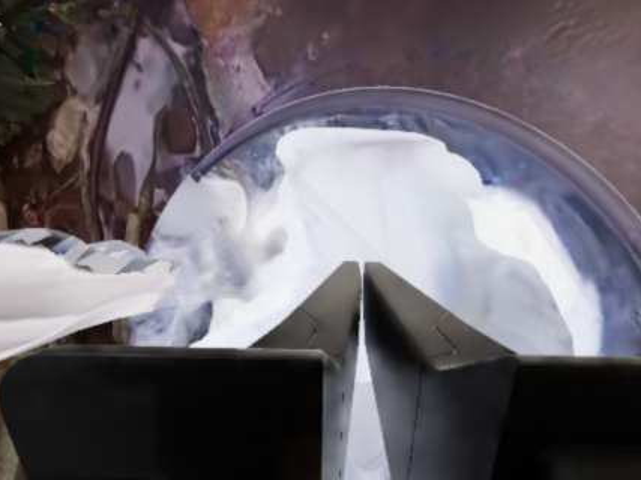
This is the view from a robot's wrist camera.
The surface at [598, 198] sits 28.2 centimetres from the camera.
In the comparison between the surface at [506, 263] and the surface at [114, 459], the closer to the camera is the surface at [114, 459].
Of the surface at [433, 303] and the surface at [44, 264], the lower depth value goes to the surface at [433, 303].
Measured from the camera, the surface at [179, 242] is 44.6 centimetres away.
The distance from the camera to the surface at [297, 219] is 32.7 centimetres.
The vector from the surface at [598, 198] to the surface at [506, 263] has a length of 10.2 centimetres.
